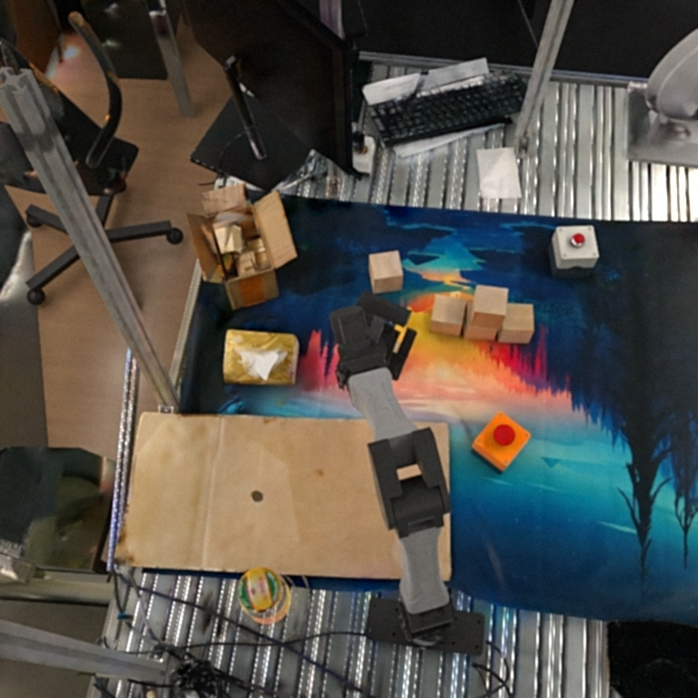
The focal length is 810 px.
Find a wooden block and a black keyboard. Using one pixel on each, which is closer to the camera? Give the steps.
Wooden block: pixel (393, 272), depth ≈ 161.0 cm
Black keyboard: pixel (417, 121), depth ≈ 180.2 cm
Comparison: 161.0 < 180.2
Answer: wooden block
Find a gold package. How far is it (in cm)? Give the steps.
Location: (252, 356)
Edges: (224, 356), (297, 361)
Apparent span = √((297 - 224)² + (361 - 356)²) = 73 px
Actual span ≈ 13.8 cm
Distance = focal length × actual span / apparent span = 810 × 13.8 / 73 = 153.1 cm
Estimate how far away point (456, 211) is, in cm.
173.8
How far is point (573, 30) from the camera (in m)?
2.927
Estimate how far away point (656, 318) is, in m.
1.629
